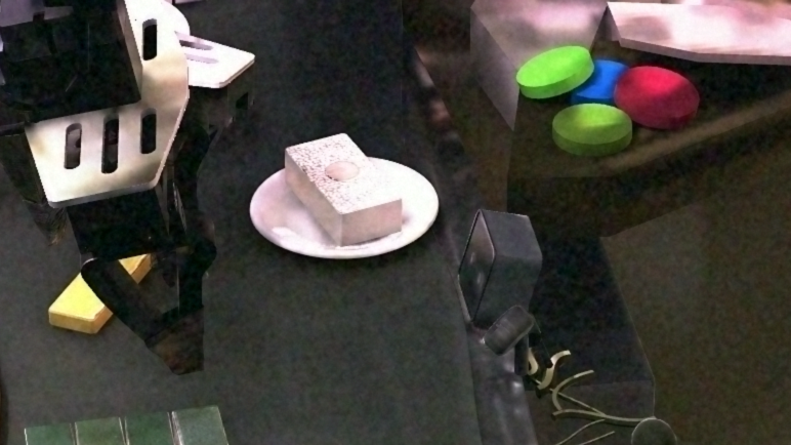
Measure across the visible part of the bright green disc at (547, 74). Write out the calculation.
True size ~ 4.9 cm
Edges: (519, 85), (591, 58)
Size in the image = sqrt((591 - 519)**2 + (85 - 58)**2) = 77 px
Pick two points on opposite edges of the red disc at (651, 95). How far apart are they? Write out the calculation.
True size ~ 5.3 cm
Edges: (615, 86), (697, 108)
Size in the image = sqrt((697 - 615)**2 + (108 - 86)**2) = 85 px
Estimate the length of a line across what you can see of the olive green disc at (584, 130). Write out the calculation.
True size ~ 5.0 cm
Edges: (552, 130), (632, 130)
Size in the image = 632 - 552 = 80 px
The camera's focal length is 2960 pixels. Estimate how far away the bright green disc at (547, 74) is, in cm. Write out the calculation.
Depth = focal length * true size / size in the image = 2960 * 4.9 / 77 = 188.4 cm
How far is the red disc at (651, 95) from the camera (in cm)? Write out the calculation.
Depth = focal length * true size / size in the image = 2960 * 5.3 / 85 = 184.6 cm
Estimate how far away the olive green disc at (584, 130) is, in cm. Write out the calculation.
Depth = focal length * true size / size in the image = 2960 * 5.0 / 80 = 185.0 cm
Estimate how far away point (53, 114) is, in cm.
117.0
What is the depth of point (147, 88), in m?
1.18
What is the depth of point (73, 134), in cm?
160.1
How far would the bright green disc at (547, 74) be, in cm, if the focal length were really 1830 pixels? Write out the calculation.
Depth = focal length * true size / size in the image = 1830 * 4.9 / 77 = 116.5 cm
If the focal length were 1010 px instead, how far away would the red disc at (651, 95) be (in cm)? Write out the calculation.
Depth = focal length * true size / size in the image = 1010 * 5.3 / 85 = 63.0 cm
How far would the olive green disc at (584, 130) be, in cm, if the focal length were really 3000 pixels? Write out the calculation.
Depth = focal length * true size / size in the image = 3000 * 5.0 / 80 = 187.5 cm
